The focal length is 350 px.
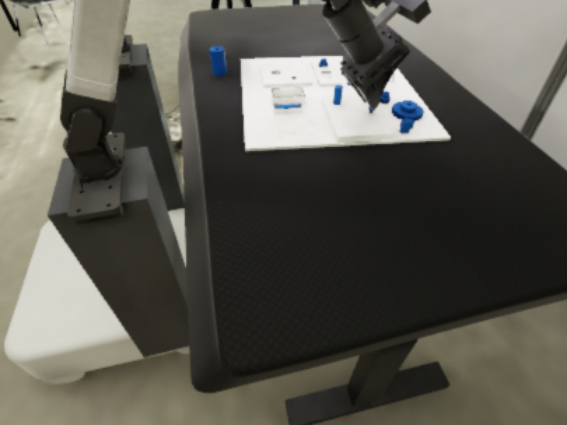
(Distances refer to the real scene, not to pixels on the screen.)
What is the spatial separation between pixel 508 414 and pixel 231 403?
791 mm

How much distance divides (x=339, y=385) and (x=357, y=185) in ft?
2.460

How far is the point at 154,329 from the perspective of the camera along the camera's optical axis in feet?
2.676

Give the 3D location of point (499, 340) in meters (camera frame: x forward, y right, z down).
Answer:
(1.159, 0.709, 0.420)

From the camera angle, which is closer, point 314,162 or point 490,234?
point 490,234

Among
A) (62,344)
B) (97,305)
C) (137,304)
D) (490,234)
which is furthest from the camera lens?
(97,305)

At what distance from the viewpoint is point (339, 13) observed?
1.635 feet

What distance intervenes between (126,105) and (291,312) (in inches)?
30.96

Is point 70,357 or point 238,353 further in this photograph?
point 70,357

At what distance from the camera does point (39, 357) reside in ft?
2.973

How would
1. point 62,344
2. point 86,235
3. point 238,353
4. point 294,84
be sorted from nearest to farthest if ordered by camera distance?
point 238,353 < point 86,235 < point 294,84 < point 62,344

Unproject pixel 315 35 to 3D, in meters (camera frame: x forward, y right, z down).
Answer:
(1.017, 0.096, -0.523)

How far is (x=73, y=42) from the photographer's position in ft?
1.360

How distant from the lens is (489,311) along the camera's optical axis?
0.416 meters

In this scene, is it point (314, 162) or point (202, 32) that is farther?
point (202, 32)

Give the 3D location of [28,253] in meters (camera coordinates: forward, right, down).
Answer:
(1.384, -0.992, 0.159)

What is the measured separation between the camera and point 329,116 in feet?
2.215

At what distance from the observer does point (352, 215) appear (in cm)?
51.8

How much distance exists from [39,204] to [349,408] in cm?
150.5

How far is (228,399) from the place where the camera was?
1.035m

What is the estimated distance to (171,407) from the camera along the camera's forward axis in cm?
101.9

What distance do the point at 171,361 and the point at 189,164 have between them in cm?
72.1

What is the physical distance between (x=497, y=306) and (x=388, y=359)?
0.411 m
